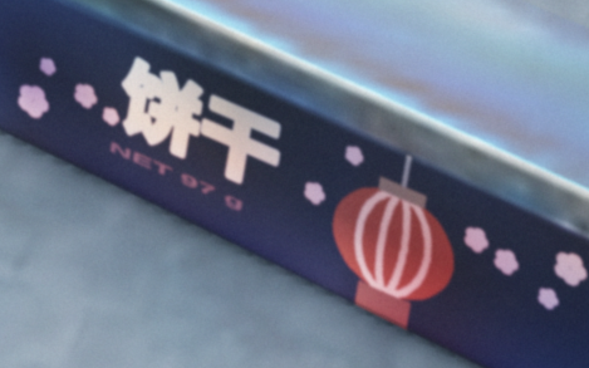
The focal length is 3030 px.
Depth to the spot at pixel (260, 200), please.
Around 55.5 cm.
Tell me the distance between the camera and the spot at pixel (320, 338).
Around 55.4 cm.
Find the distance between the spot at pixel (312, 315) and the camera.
Around 55.8 cm.
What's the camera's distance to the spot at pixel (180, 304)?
Around 55.7 cm.
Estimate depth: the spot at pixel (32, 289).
Around 55.8 cm.
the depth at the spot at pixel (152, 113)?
Around 55.6 cm.
